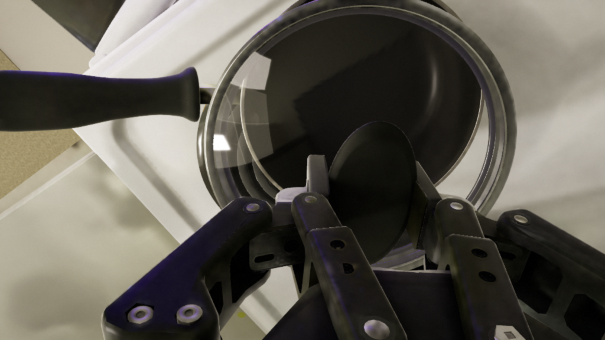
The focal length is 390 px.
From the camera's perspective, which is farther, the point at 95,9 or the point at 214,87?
the point at 95,9

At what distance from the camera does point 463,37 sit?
0.542ft

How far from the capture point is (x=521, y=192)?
14.19 inches

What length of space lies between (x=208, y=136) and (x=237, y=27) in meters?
0.134

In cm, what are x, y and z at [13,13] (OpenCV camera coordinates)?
(-82.5, -44.6, 112.3)

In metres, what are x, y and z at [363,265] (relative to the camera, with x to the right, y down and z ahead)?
(0.014, 0.022, 0.091)

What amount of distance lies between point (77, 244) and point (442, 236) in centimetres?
36.1

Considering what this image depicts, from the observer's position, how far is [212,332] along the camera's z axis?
0.263 feet

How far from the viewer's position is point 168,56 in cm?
29.5

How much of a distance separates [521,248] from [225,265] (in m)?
0.089

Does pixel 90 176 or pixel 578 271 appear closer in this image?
pixel 578 271

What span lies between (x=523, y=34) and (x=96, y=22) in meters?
0.429

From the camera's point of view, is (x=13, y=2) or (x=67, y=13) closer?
(x=67, y=13)

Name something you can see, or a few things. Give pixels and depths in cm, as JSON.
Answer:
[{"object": "small black saucepan", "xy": [86, 97], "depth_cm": 21.3}]

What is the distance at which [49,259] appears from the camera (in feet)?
1.232

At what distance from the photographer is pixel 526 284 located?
0.422ft

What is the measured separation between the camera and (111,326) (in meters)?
0.078

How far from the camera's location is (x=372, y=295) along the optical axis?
8.3cm
